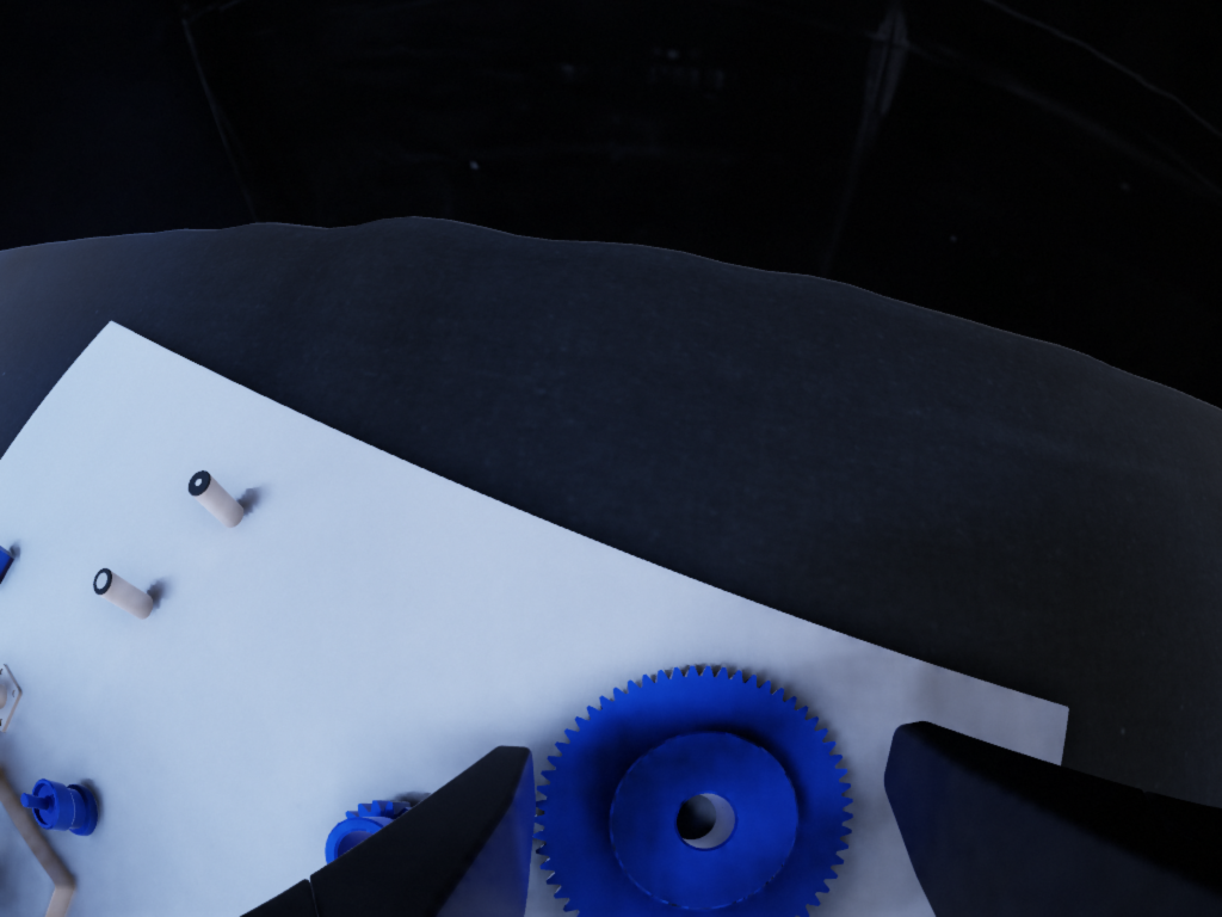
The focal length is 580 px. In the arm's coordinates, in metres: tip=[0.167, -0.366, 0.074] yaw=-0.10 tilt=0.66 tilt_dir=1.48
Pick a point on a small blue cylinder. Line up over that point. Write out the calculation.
Small blue cylinder: at (72, 802)
Going straight down, the gripper lands at: (691, 783)
Offset right in the picture: about -0.152 m
Offset up in the picture: about -0.030 m
Picture right, in the arm's axes = (cos(yaw), sin(yaw)) = (cos(-0.10), sin(-0.10)) = (0.995, -0.100)
Picture up, in the arm's axes = (-sin(yaw), cos(yaw)) = (0.100, 0.995)
Move = offset right * picture right + offset up * picture up = -0.152 * (0.995, -0.100) + (-0.030) * (0.100, 0.995) = (-0.154, -0.015) m
Target = tip + move = (0.167, -0.366) + (-0.154, -0.015) = (0.013, -0.381) m
Distance to move = sqrt((-0.154)^2 + (-0.015)^2) = 0.155 m
Already lined up (within 0.02 m)? 0.155 >= 0.02, so no
